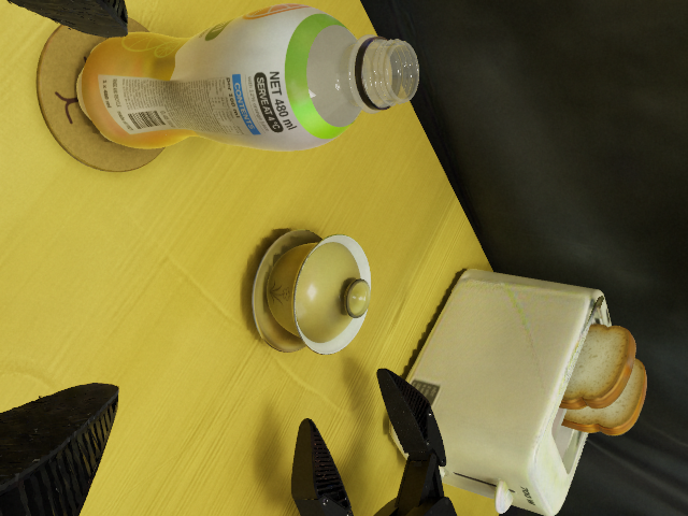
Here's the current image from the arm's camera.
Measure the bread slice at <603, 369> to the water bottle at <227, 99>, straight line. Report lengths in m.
0.479 metres
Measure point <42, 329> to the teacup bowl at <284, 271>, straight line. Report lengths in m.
0.170 metres
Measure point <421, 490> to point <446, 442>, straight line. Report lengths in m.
0.107 metres
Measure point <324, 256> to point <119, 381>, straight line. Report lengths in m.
0.164 metres
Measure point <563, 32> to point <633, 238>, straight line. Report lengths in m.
0.227 metres
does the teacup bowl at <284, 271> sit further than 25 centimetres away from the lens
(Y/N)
Y
